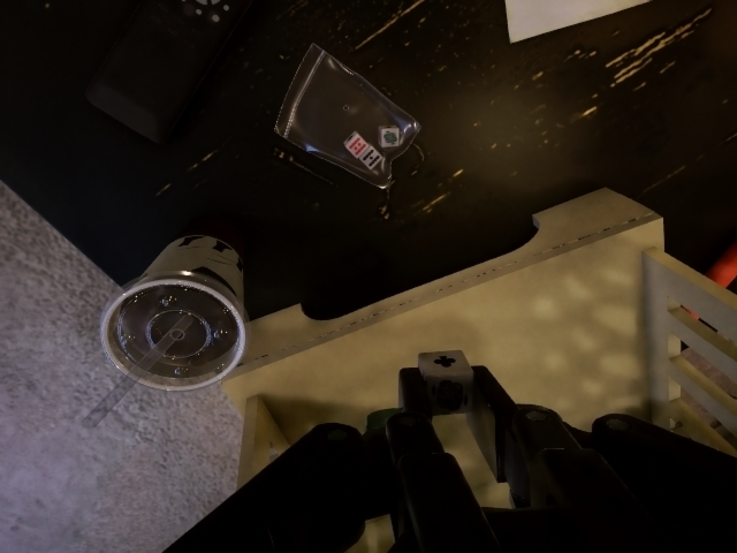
From the lens, the drinking straw @ (131, 379) is about 27.6 cm away.
Between the spot at pixel (358, 535) and the black remote @ (151, 92), the more distant from the lens is the black remote @ (151, 92).
In the comparison between the spot at pixel (237, 418) and the spot at pixel (440, 308), the closer to the camera is the spot at pixel (440, 308).
The picture puts the spot at pixel (325, 401) at a depth of 45.1 cm.
Looking through the camera, the spot at pixel (631, 128) is about 46.5 cm away.
Seen from the camera, of the spot at pixel (609, 539) and the spot at pixel (526, 184) the further one is the spot at pixel (526, 184).
Between the drinking straw @ (131, 379) and the black remote @ (151, 92), the distance is 22.1 cm.
